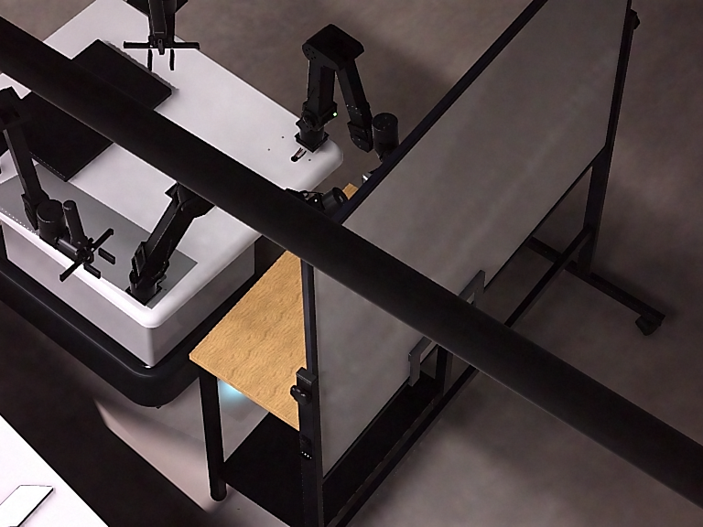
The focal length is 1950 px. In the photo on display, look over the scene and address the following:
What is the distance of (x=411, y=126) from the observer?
5.79m

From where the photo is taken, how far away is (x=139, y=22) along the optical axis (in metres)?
5.06

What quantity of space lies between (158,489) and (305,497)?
80.7 cm

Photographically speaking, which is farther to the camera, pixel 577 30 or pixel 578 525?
pixel 578 525

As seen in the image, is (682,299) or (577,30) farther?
(682,299)

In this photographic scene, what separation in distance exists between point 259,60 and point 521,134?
1.78m

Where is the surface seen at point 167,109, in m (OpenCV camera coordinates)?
(-0.462, -0.387, 4.894)

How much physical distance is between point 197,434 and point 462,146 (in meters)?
1.49

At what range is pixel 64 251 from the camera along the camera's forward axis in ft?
14.10

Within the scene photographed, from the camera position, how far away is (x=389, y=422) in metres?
5.07

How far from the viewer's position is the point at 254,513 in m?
5.06

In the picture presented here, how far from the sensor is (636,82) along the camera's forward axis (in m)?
5.90

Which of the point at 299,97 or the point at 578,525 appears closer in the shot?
the point at 578,525

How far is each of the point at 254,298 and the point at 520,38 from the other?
983mm

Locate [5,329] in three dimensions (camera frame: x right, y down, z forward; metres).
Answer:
(-0.949, 0.182, 5.371)

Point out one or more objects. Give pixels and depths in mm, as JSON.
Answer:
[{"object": "whiteboard", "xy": [545, 114], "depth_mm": 4380}, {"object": "phone", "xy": [28, 494], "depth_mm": 4225}]

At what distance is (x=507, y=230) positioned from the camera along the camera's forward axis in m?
4.58

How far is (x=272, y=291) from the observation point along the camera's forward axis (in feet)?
15.07
